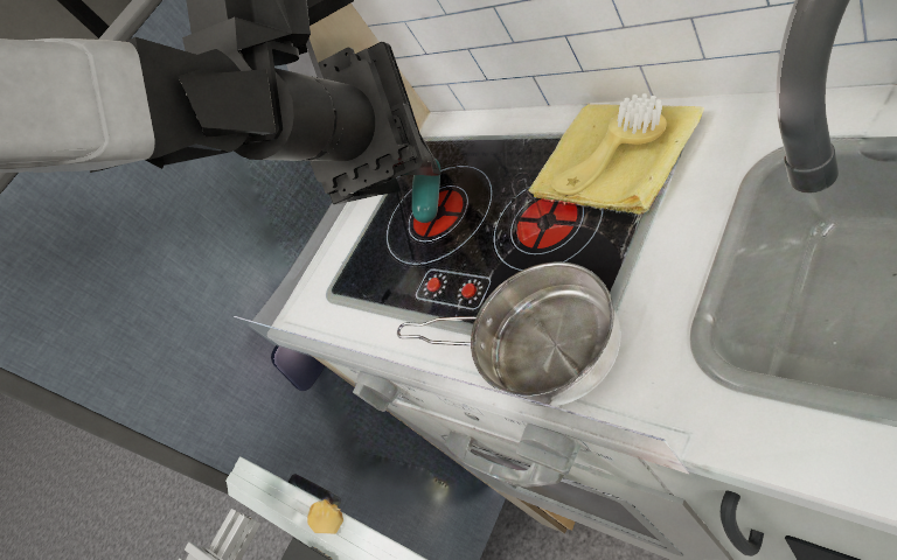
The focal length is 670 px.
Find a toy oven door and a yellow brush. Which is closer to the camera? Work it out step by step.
Toy oven door: at (648, 516), depth ≈ 57.7 cm
Yellow brush: at (630, 121), depth ≈ 49.5 cm
Depths: 49.5 < 57.7
Answer: yellow brush
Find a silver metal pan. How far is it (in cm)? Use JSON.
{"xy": [565, 310], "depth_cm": 46.0}
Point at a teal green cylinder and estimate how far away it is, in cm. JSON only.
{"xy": [422, 211], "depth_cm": 57.7}
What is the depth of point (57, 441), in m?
1.95
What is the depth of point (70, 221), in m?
0.56
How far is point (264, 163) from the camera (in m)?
0.70
